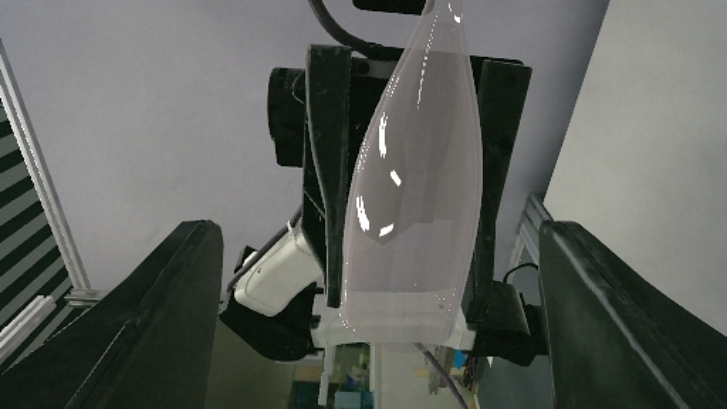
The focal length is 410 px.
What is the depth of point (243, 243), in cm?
83.7
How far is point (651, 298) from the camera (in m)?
0.078
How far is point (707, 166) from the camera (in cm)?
37.6
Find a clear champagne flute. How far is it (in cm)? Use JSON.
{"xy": [419, 121], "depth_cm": 13.9}
